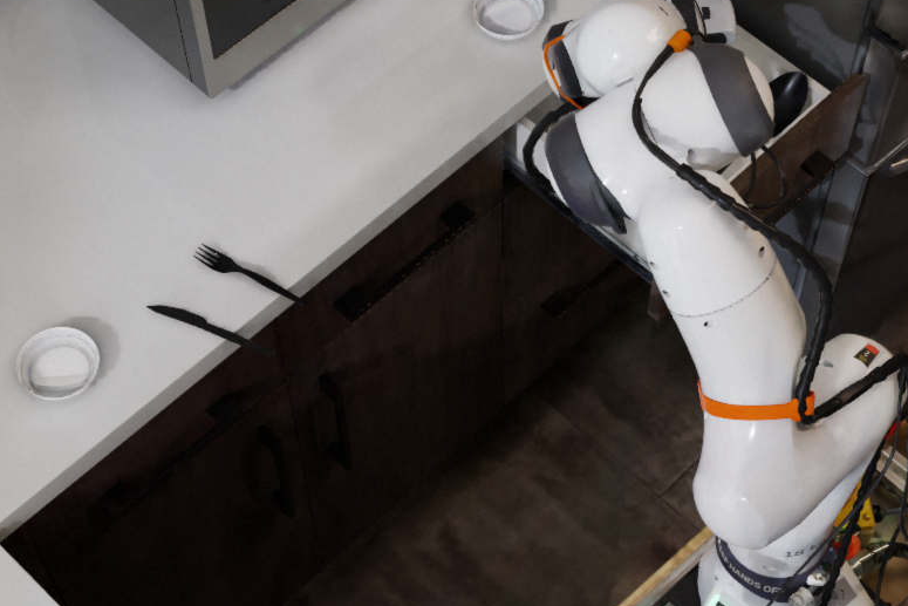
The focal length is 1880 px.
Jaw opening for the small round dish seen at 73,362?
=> Approx. 0.09 metres
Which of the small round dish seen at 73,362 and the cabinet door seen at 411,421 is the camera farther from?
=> The cabinet door
